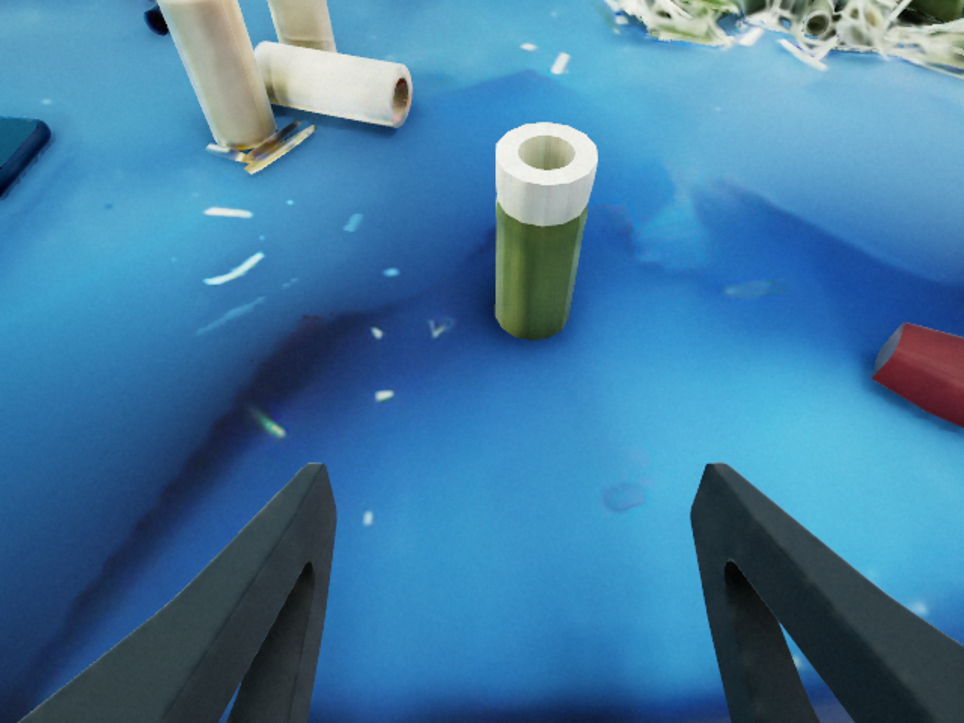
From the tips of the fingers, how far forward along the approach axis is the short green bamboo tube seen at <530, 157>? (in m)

0.099

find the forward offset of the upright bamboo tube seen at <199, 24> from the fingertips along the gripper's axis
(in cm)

18.5

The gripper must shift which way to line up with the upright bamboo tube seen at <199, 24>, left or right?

left

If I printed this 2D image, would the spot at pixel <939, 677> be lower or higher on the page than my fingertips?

lower

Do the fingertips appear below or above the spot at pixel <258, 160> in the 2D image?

below

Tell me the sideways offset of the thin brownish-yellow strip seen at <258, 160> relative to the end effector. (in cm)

left: 10.1

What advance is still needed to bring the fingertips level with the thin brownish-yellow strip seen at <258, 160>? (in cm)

18.7

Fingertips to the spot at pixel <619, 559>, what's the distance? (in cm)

7.3

